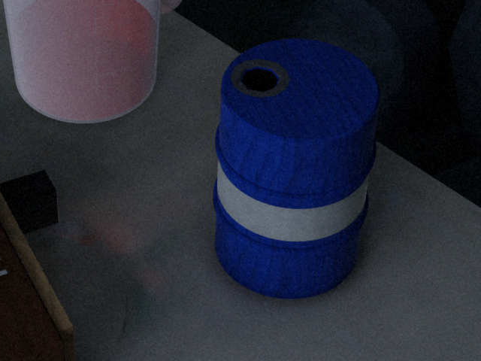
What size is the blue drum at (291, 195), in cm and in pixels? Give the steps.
Real size ≈ 10.4 cm
Opposite edges: (284, 298), (303, 39)
Size in the image = √((303 - 284)² + (298 - 39)²) = 260 px
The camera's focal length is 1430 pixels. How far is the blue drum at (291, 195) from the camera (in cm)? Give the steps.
Distance from the camera = focal length × real size / size in the image = 1430 × 10.4 / 260 = 57.2 cm
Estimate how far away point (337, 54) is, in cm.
55.4
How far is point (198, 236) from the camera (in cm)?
60.6
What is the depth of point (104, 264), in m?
0.59
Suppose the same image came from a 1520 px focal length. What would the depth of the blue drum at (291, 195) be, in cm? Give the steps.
Distance from the camera = focal length × real size / size in the image = 1520 × 10.4 / 260 = 60.8 cm
